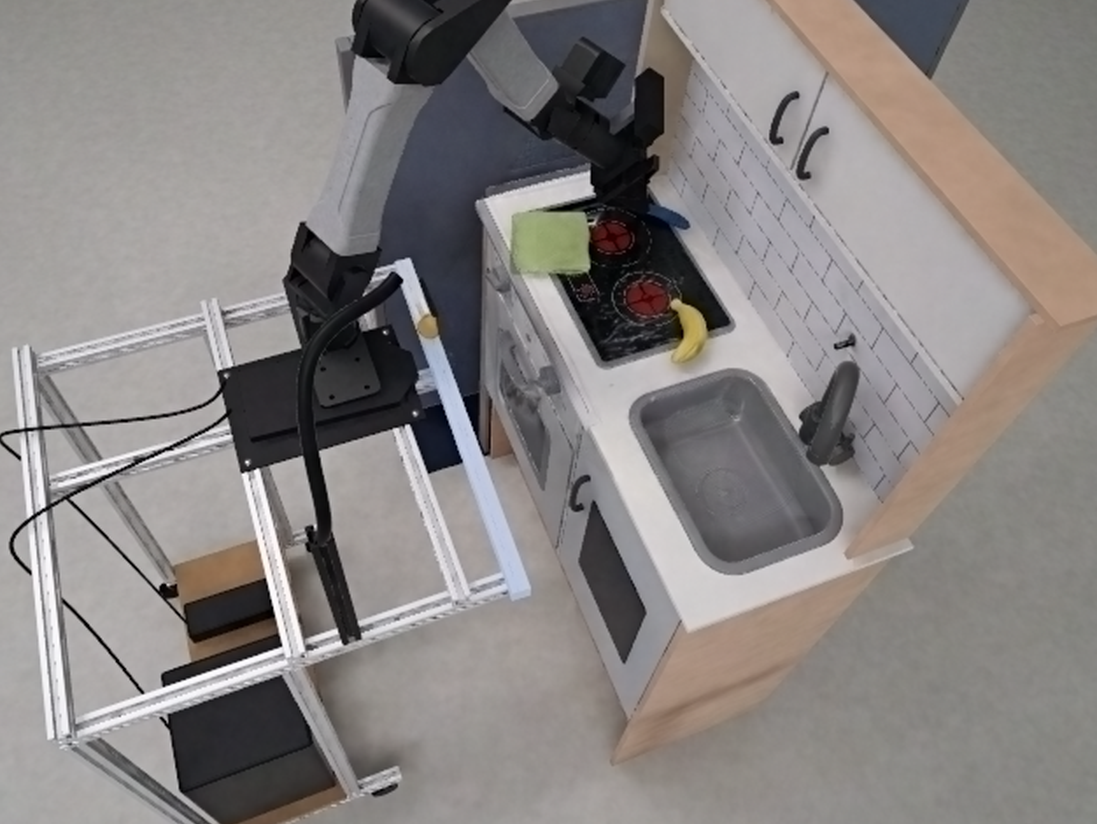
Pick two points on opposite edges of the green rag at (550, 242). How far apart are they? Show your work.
True span ≈ 10.5 cm
Opposite edges: (510, 241), (588, 243)
Span in the image = √((588 - 510)² + (243 - 241)²) = 78 px
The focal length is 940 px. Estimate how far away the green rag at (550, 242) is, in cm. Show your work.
Distance from the camera = focal length × true span / span in the image = 940 × 10.5 / 78 = 126.5 cm
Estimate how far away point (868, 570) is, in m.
1.10
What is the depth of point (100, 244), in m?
2.15
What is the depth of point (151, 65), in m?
2.51
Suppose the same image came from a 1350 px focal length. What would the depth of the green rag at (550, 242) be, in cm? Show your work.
Distance from the camera = focal length × true span / span in the image = 1350 × 10.5 / 78 = 181.7 cm
